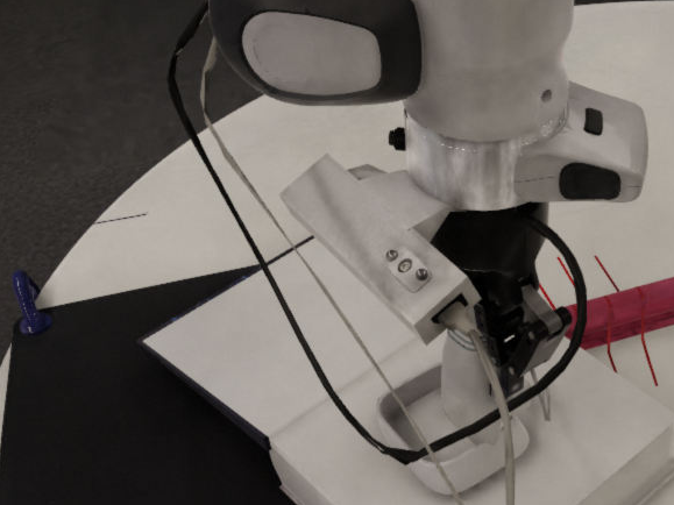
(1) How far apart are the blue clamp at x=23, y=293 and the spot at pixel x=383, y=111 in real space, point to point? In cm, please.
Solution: 45.1cm
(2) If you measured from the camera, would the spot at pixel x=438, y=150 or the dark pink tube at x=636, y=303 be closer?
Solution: the spot at pixel x=438, y=150
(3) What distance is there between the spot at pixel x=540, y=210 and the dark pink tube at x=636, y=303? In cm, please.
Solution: 33.8cm
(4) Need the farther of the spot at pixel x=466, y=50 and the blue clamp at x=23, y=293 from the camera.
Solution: the blue clamp at x=23, y=293
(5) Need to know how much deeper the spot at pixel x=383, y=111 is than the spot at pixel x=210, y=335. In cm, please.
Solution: 30.5cm
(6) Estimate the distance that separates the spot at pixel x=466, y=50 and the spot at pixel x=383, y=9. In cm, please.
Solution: 4.4cm
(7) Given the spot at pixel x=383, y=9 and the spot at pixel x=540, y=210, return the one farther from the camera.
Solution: the spot at pixel x=540, y=210
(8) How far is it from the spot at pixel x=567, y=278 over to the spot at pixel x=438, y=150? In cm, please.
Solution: 45.1cm
